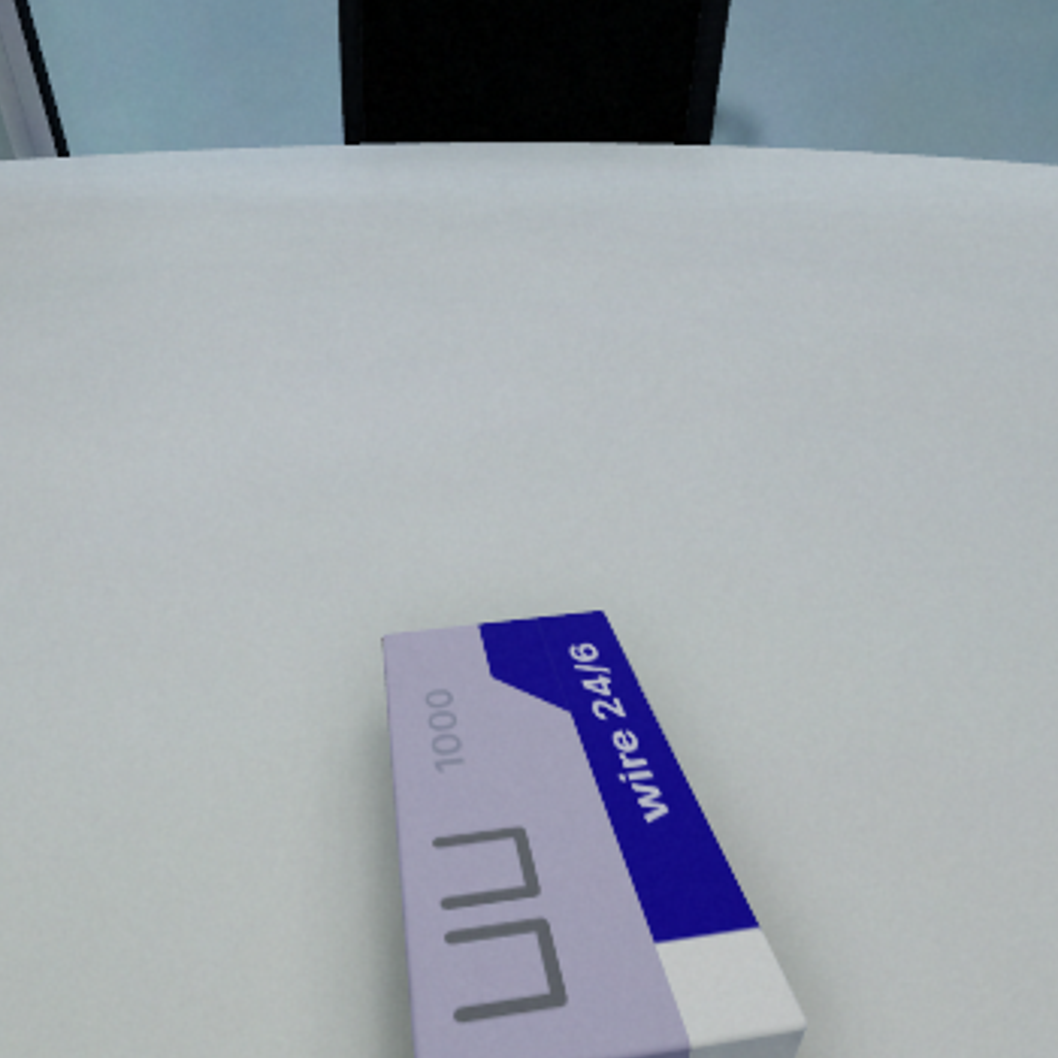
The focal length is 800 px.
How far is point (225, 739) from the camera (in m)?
0.10
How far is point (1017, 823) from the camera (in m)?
0.09
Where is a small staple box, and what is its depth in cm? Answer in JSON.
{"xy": [557, 993], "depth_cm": 5.7}
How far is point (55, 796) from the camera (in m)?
0.09
